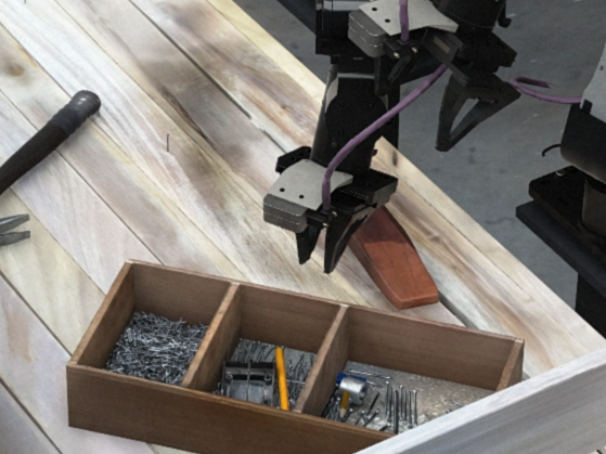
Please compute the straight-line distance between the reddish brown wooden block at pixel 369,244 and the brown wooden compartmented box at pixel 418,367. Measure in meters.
The distance is about 0.18 meters.
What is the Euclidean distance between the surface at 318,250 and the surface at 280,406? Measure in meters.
That's roughly 0.24 meters.
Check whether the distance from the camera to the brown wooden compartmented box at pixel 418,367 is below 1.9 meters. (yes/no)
no
